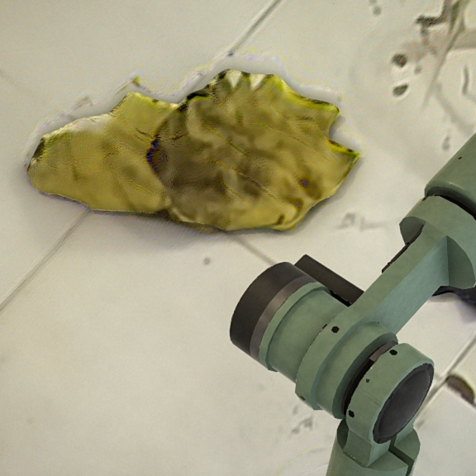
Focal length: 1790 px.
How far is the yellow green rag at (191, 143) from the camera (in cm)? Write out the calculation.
True size ≈ 30.3 cm
Edges: (67, 124), (351, 168)
Apparent size = √((351 - 67)² + (168 - 124)²) = 287 px
Distance from the camera = focal length · true size / apparent size = 1790 · 30.3 / 287 = 189.0 cm
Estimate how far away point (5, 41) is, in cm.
195.5
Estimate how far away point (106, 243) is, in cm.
184.7
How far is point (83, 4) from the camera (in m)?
1.974
